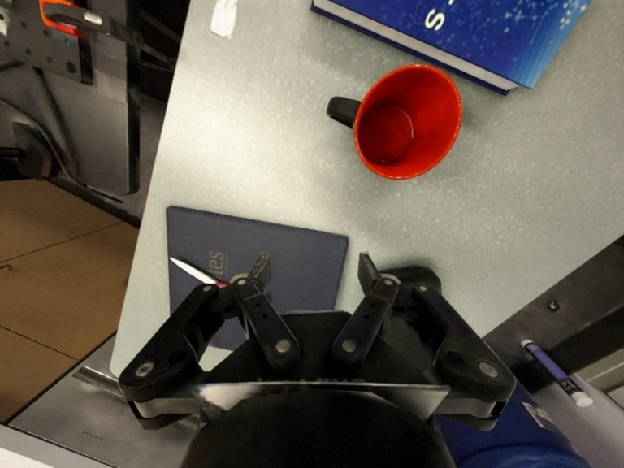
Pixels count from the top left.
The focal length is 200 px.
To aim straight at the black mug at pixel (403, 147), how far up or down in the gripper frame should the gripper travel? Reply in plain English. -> The tool-frame vertical offset from the gripper line to the black mug comes out to 0.09 m up.
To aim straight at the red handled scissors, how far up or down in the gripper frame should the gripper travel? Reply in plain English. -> The tool-frame vertical offset from the gripper line to the red handled scissors comes out to 0.11 m down.
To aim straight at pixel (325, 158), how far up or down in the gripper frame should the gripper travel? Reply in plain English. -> The tool-frame vertical offset from the gripper line to pixel (325, 158) comes out to 0.08 m up.
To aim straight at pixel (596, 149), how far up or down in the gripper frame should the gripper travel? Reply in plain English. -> The tool-frame vertical offset from the gripper line to pixel (596, 149) comes out to 0.09 m up.
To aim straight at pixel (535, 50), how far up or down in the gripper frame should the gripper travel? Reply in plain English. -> The tool-frame vertical offset from the gripper line to pixel (535, 50) comes out to 0.17 m up.
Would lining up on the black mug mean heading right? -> Yep.
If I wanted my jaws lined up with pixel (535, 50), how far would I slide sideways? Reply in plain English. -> In the left-right direction, pixel (535, 50) is displaced from the claw by 0.20 m right.
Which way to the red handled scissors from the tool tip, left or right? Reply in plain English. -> In the photo, the red handled scissors are found to the left of the gripper.
